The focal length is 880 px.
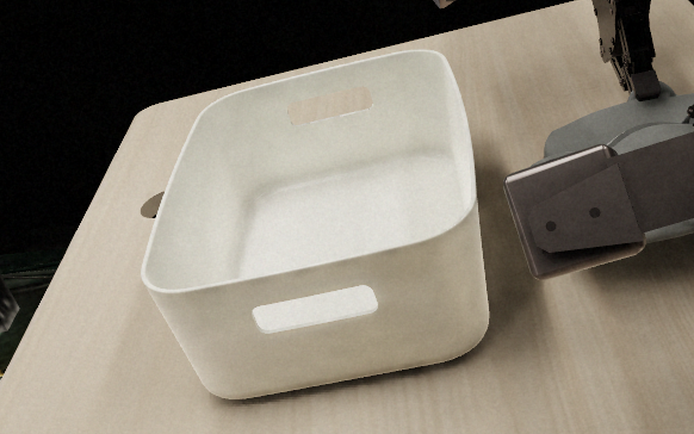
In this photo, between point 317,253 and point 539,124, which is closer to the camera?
point 317,253

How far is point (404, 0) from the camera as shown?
176.0 centimetres

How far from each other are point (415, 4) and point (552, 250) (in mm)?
1478

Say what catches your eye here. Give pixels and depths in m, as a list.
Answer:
- white plastic basket (236, 227): 0.701 m

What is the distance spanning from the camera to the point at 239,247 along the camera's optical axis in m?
0.686

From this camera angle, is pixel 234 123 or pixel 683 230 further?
pixel 234 123

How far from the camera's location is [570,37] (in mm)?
869

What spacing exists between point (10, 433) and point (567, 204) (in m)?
0.405

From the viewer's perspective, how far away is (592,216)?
350 millimetres

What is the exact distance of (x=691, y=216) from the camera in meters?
0.342

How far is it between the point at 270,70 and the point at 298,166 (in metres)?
1.084

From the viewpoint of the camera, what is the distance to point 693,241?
1.828 feet

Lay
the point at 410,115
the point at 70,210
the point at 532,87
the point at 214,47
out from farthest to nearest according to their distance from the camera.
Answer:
1. the point at 70,210
2. the point at 214,47
3. the point at 532,87
4. the point at 410,115

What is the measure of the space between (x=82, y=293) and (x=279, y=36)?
3.741 ft

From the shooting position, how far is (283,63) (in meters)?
1.784

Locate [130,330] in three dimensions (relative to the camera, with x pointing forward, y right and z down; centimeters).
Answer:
(63.6, -15.7, 8.3)

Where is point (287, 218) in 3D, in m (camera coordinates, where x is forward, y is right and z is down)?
(0.707, -0.047, 0.001)

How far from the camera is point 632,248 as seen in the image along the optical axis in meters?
0.349
